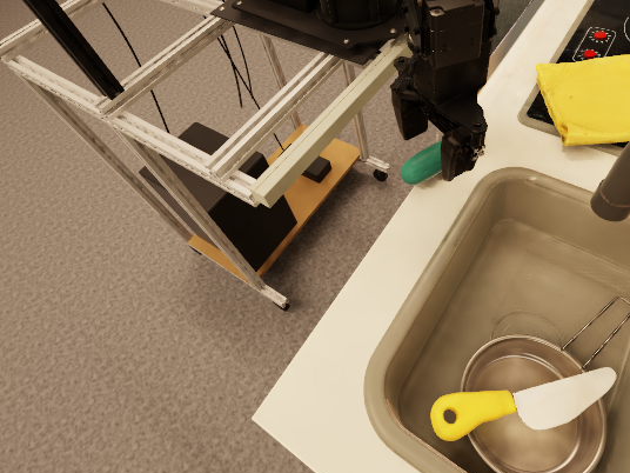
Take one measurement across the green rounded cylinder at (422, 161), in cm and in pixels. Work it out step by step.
Actual size ≈ 2.4 cm
Edges: (417, 152), (431, 177)
Size in pixels = √((431 − 417)² + (177 − 152)²) = 29 px
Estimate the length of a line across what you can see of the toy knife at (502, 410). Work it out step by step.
Actual size ≈ 12.4 cm
Edges: (431, 423), (605, 393)
Size in pixels = √((605 − 431)² + (423 − 393)²) = 177 px
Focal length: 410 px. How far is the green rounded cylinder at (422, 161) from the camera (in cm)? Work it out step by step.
Depth = focal length × actual size / size in pixels = 410 × 2.4 / 29 = 33.9 cm
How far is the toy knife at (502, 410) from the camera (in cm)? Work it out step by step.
Depth = focal length × actual size / size in pixels = 410 × 12.4 / 177 = 28.7 cm
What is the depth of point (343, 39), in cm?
46.9
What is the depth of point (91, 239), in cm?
117.1
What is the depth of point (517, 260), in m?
0.382
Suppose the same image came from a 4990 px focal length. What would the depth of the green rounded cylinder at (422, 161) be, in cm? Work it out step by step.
Depth = focal length × actual size / size in pixels = 4990 × 2.4 / 29 = 413.0 cm
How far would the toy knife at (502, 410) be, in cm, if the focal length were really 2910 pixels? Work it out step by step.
Depth = focal length × actual size / size in pixels = 2910 × 12.4 / 177 = 203.9 cm
